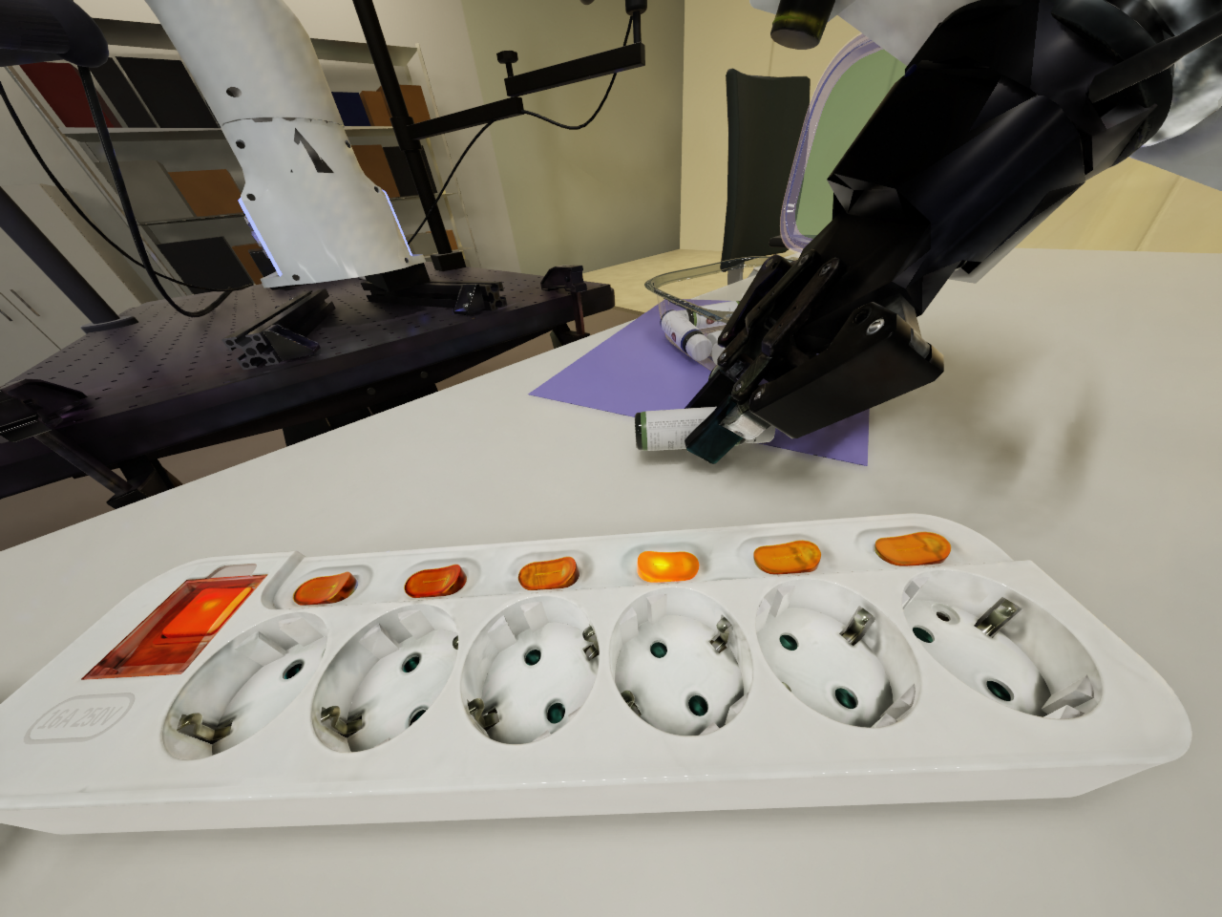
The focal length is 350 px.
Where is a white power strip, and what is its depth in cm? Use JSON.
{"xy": [291, 691], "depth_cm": 11.6}
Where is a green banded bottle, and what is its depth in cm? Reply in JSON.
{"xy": [673, 425], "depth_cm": 20.2}
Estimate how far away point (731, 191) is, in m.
1.20
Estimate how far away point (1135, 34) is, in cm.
9.0
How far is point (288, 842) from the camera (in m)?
0.10
